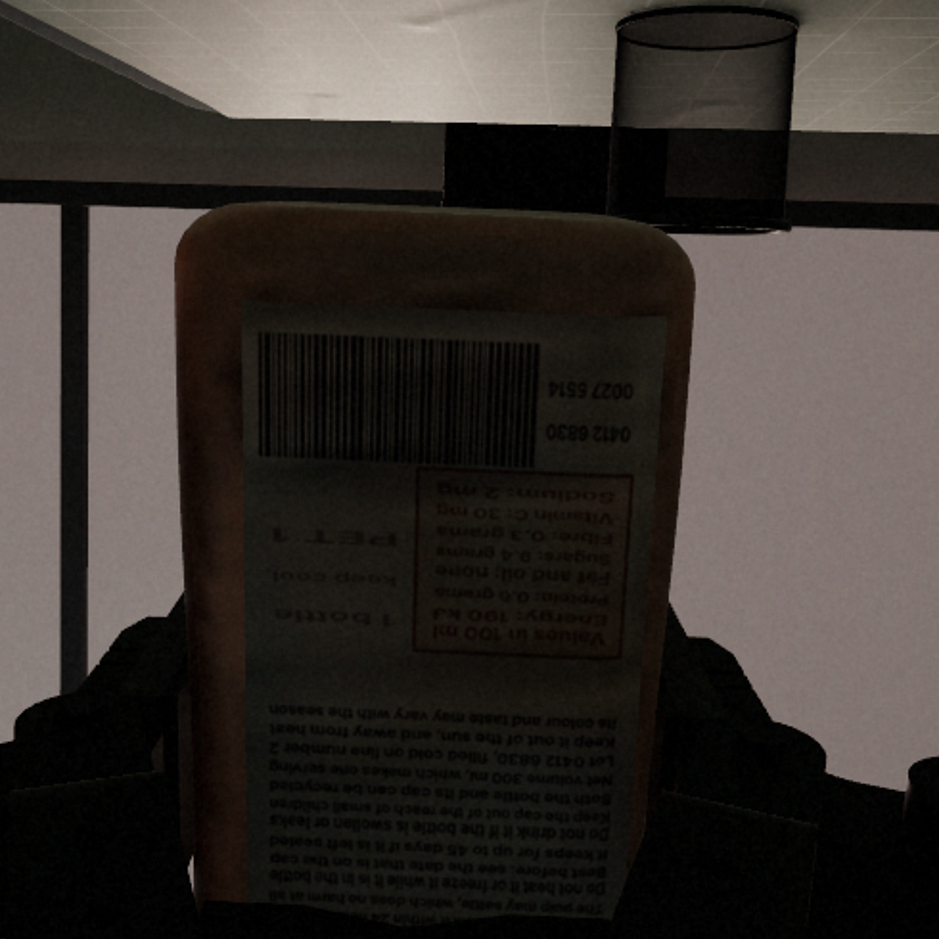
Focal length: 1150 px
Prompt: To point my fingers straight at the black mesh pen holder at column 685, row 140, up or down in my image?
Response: up

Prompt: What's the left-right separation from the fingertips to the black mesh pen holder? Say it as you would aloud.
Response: right one hundred six millimetres

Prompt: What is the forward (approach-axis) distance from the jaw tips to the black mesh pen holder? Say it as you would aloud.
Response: three hundred eighty-six millimetres

